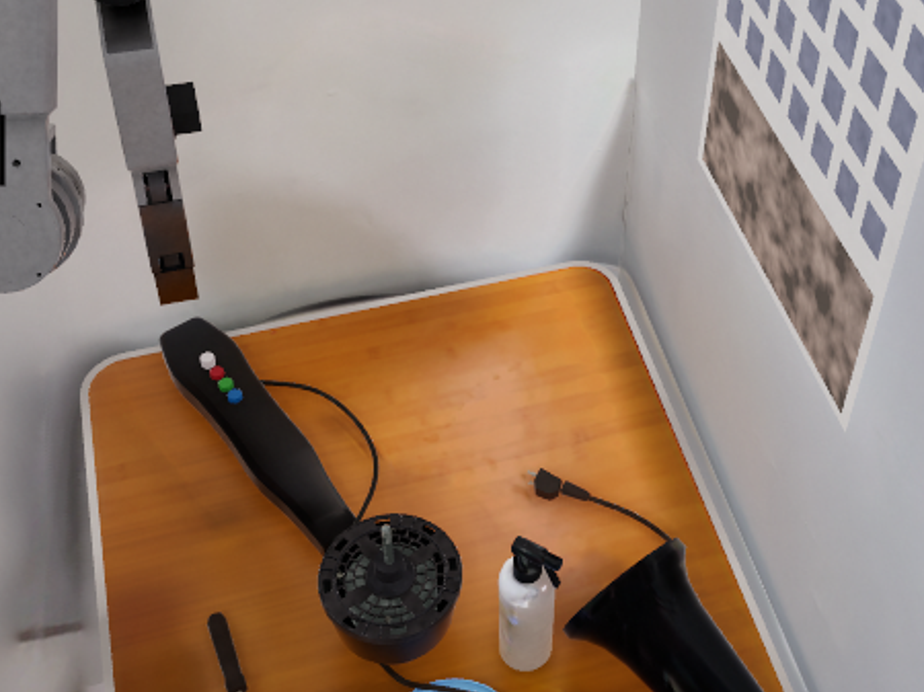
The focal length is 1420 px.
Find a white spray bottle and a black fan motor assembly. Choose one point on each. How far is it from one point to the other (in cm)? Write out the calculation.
White spray bottle: pixel (524, 651), depth ≈ 127.8 cm
Black fan motor assembly: pixel (393, 604), depth ≈ 125.7 cm
Offset across the image ≈ 12.5 cm
Depth offset = 127.8 - 125.7 = 2.1 cm
Distance = sqrt(offset across the image^2 + depth offset^2) = sqrt(12.5^2 + 2.1^2) = 12.7 cm
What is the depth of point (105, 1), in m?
1.081
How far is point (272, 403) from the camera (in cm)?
145.4
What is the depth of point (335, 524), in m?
1.361
